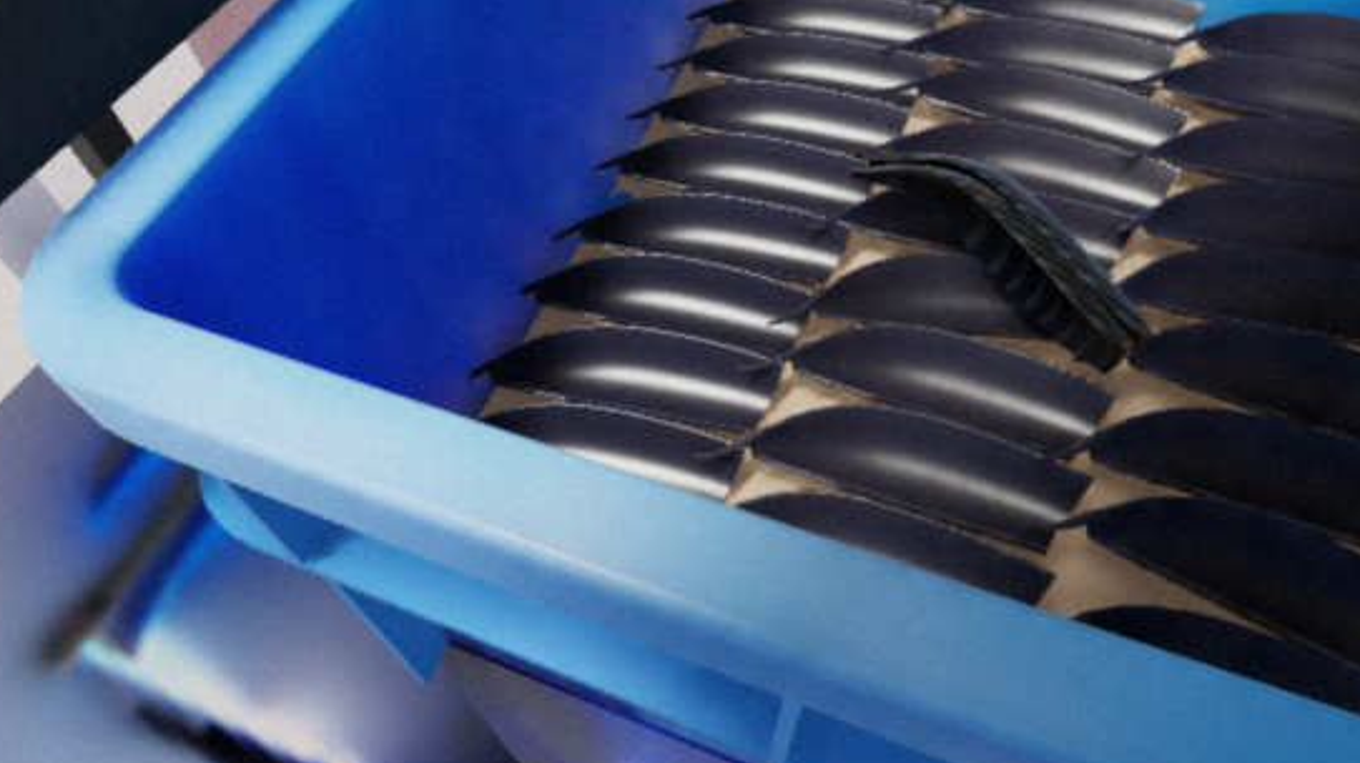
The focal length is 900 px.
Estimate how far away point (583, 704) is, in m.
0.301
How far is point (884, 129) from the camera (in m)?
0.378
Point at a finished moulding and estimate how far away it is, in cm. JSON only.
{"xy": [749, 156], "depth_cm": 37.6}
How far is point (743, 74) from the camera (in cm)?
41.2
